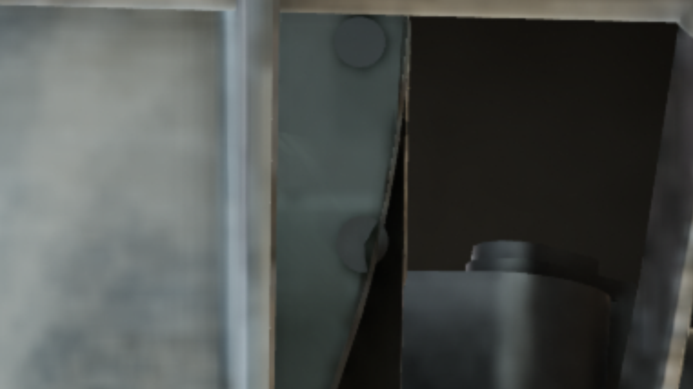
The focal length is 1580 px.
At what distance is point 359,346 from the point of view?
0.849 feet

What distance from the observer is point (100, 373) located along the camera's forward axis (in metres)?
0.178

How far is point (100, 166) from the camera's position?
162mm

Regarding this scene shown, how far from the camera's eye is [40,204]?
16.5cm

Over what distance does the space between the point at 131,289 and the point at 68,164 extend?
0.67 inches

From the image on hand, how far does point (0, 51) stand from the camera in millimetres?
155

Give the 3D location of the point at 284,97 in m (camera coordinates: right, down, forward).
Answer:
(-0.010, -0.015, 0.246)

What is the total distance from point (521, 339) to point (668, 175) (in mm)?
359

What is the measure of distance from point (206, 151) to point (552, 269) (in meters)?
0.371

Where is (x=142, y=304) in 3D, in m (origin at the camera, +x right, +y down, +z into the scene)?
(-0.022, 0.012, 0.172)

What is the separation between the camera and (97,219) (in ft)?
0.544

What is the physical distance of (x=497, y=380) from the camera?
497mm

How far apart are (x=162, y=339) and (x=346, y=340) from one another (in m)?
0.055

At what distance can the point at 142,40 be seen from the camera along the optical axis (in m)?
0.154

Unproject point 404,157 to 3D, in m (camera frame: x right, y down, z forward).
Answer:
(0.009, -0.006, 0.258)

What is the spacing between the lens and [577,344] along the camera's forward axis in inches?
19.88
